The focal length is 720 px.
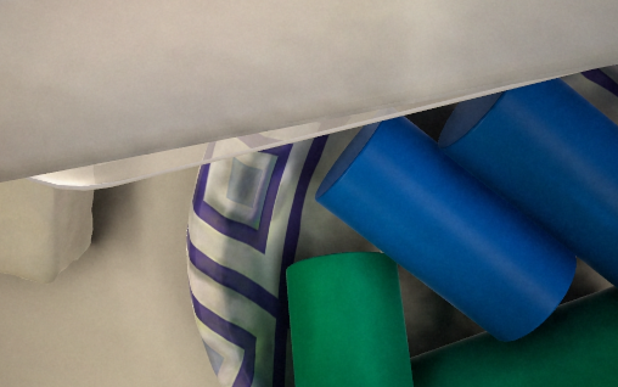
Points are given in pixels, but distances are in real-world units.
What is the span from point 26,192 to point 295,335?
7.7 centimetres

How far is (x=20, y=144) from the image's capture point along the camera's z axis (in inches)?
2.90

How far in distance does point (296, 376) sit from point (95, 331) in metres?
0.081

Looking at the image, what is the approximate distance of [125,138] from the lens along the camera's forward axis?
0.072m

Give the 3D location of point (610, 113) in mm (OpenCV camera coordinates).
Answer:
(76, -20, 181)

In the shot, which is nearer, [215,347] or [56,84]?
[56,84]

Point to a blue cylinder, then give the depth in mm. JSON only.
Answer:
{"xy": [461, 246], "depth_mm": 164}

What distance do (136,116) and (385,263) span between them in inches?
4.56

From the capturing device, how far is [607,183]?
0.512ft

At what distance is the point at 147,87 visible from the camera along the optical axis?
7.0 cm

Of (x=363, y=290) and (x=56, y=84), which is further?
(x=363, y=290)

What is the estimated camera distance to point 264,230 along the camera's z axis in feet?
0.607

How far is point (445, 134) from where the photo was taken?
17.2cm

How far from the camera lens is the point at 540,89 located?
154mm

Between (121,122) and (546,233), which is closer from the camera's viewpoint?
(121,122)

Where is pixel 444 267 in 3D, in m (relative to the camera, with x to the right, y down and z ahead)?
(0.032, 0.017, 0.167)

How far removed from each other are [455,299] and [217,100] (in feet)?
0.385

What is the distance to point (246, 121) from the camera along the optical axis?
7.1 cm
